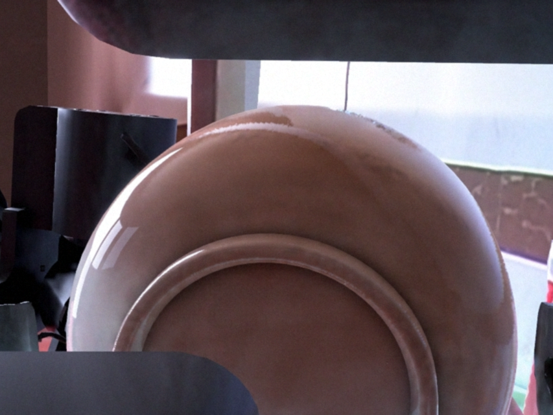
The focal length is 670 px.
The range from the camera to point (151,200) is 14 centimetres.
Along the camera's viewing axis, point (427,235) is 14 centimetres out.
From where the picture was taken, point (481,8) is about 3 centimetres away.
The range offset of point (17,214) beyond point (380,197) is 18 centimetres.
